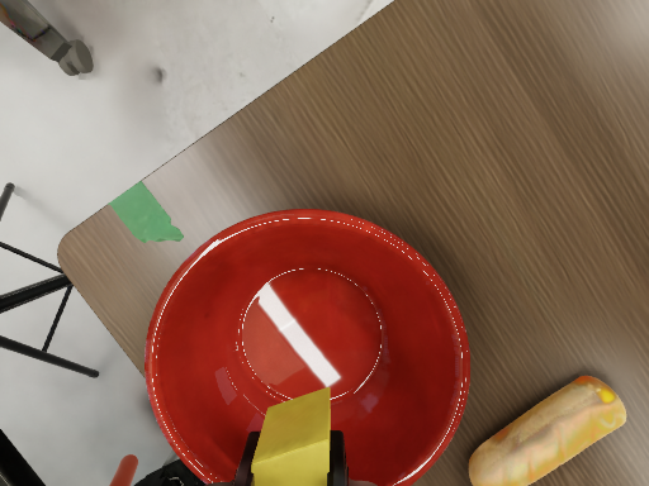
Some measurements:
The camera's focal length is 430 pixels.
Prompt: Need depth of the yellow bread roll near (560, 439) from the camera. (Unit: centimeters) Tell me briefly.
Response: It's about 24.3 cm away.

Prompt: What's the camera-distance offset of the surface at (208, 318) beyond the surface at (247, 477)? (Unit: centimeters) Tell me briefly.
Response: My estimate is 9.5 cm.

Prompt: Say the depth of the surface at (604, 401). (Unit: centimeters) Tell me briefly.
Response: Approximately 24.1 cm.

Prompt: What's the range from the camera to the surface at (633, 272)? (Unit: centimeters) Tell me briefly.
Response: Around 25.1 cm.

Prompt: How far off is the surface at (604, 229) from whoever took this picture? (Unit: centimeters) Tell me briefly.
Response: Roughly 24.8 cm from the viewpoint.

